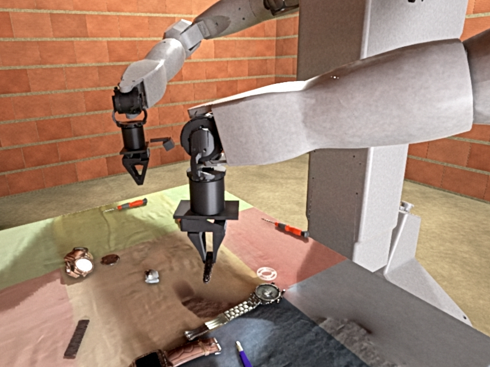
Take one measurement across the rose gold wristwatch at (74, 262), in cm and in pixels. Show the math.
Physical span ≈ 5.2 cm
Edges: (65, 263), (93, 261)
Span in pixels = √((93 − 65)² + (263 − 261)²) = 28 px
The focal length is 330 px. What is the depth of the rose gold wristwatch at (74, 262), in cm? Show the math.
Depth = focal length × physical span ÷ span in pixels = 330 × 5.2 ÷ 28 = 61.3 cm
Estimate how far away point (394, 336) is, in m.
0.47
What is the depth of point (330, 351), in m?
0.45
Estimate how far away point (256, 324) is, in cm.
49.9
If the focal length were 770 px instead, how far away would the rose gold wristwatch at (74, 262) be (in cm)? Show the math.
Depth = focal length × physical span ÷ span in pixels = 770 × 5.2 ÷ 28 = 143.0 cm
